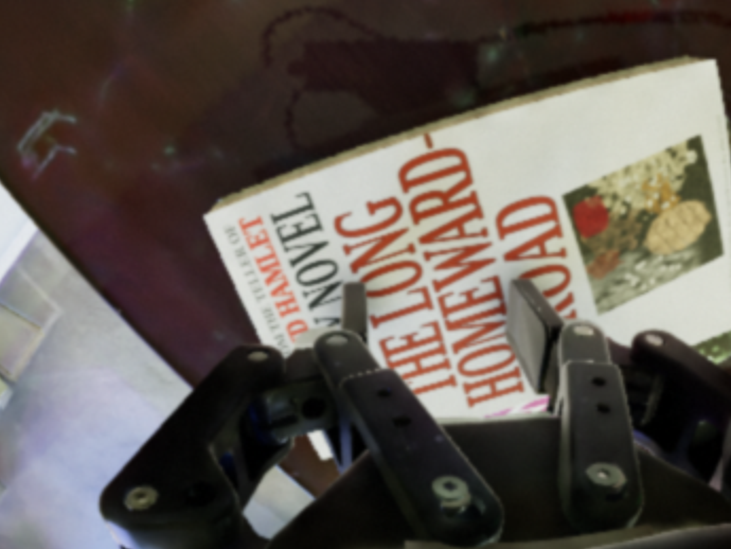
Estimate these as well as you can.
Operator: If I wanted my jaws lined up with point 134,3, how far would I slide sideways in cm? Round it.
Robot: The off-center distance of point 134,3 from the gripper centerline is 11 cm to the left.
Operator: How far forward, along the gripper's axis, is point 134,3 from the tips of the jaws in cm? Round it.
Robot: The forward distance from the fingertips along the gripper's pointing direction to point 134,3 is 5 cm.
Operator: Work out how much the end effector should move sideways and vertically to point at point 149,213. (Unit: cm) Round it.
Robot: The end effector points straight at point 149,213 after shifting 11 cm to the left and 2 cm up.
